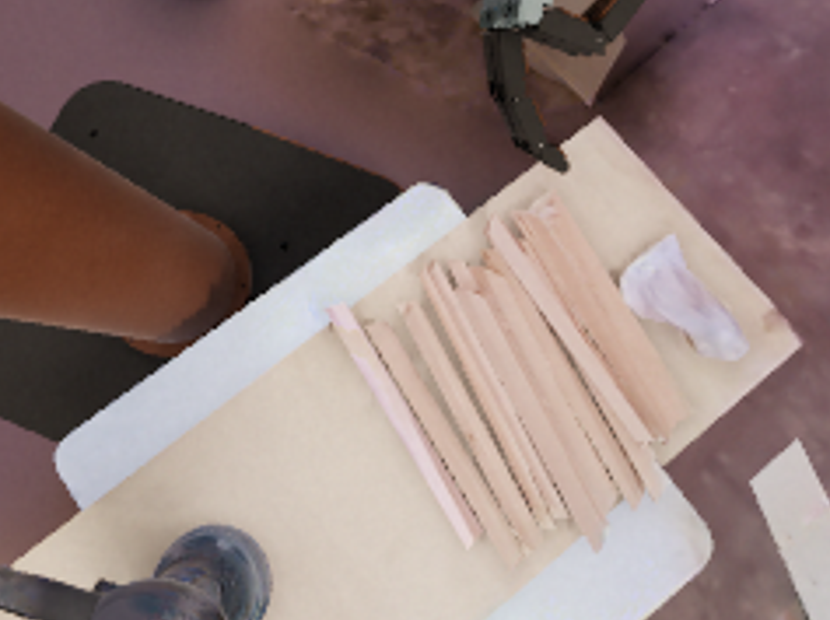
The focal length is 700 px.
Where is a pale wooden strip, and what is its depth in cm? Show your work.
Pixel: (411, 425)
Edges: (334, 305), (475, 541)
Apparent size = √((475 − 334)² + (541 − 305)²) = 275 px
Physical size ≈ 27.9 cm
Distance = focal length × physical size ÷ apparent size = 700 × 27.9 ÷ 275 = 71.0 cm
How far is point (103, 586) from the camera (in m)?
0.658
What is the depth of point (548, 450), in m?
0.695
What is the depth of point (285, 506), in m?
0.711
